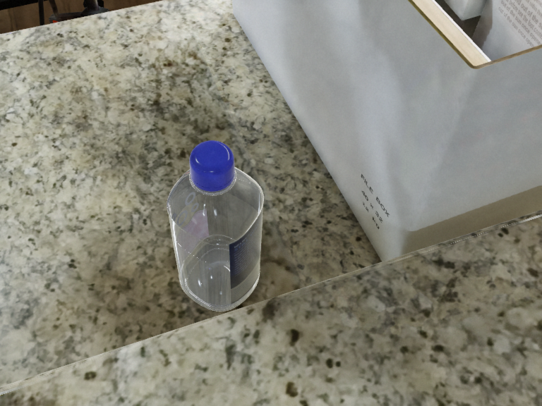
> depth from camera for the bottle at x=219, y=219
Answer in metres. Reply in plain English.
About 0.430 meters from the camera.
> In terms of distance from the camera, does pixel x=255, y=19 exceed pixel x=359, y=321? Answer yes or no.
Yes.
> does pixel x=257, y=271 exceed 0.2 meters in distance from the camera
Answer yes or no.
Yes.
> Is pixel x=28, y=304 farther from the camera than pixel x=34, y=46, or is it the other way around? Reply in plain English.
Pixel x=34, y=46.
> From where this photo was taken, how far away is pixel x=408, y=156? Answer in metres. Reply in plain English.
Its depth is about 0.449 meters.
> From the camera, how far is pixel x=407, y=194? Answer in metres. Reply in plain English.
About 0.472 meters.
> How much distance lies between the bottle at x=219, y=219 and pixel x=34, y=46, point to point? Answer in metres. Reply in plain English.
About 0.417 meters.
